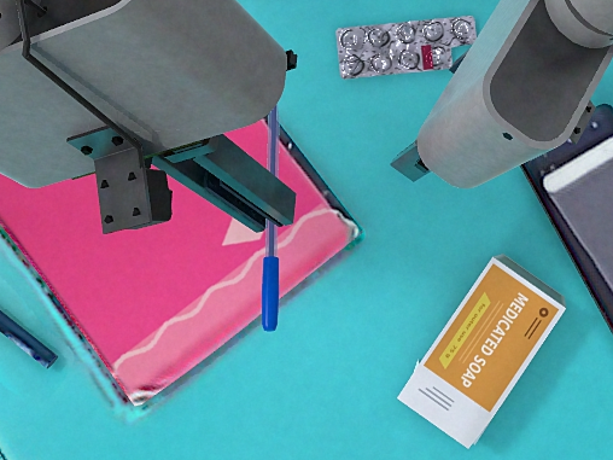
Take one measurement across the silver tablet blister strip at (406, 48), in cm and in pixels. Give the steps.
Actual span ≈ 3.5 cm
Endpoints: (404, 22), (409, 72)
Span in pixels = √((409 - 404)² + (72 - 22)²) = 50 px
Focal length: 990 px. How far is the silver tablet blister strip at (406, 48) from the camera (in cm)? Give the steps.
Distance = focal length × actual span / span in pixels = 990 × 3.5 / 50 = 69.3 cm
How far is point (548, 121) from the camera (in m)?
0.448
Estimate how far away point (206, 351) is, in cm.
65.5
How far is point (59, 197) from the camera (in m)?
0.662
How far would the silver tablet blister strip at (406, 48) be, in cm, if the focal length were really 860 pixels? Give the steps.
Distance = focal length × actual span / span in pixels = 860 × 3.5 / 50 = 60.2 cm
